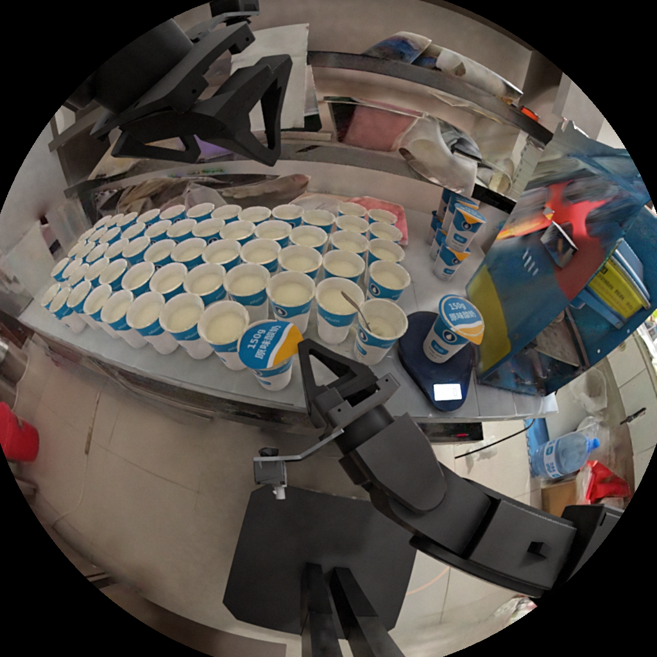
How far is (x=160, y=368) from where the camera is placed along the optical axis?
12.92 inches

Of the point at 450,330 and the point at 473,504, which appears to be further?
the point at 450,330

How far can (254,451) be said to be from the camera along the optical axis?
932 mm

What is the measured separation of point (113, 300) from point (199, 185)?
394mm

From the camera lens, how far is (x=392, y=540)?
0.565 m

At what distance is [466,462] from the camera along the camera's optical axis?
3.125 ft

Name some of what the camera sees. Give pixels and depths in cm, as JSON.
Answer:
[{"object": "large blue box", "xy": [582, 280], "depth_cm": 16.1}, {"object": "open cup", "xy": [187, 312], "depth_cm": 31.4}]

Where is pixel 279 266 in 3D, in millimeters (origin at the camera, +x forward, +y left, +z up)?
(469, 100, 126)

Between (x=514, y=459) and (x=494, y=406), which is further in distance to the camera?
(x=514, y=459)

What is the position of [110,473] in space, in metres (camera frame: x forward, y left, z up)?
(0.698, 1.116, -0.741)

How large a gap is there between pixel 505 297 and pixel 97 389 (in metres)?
1.847

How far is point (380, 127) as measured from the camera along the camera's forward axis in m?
0.355

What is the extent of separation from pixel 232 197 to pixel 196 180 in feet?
0.539

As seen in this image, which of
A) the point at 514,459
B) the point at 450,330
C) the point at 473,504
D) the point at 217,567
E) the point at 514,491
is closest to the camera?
the point at 473,504

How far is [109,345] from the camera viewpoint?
1.096ft

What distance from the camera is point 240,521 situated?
733 mm

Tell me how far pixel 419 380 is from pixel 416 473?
20.2 centimetres

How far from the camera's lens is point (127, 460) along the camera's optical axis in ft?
2.516
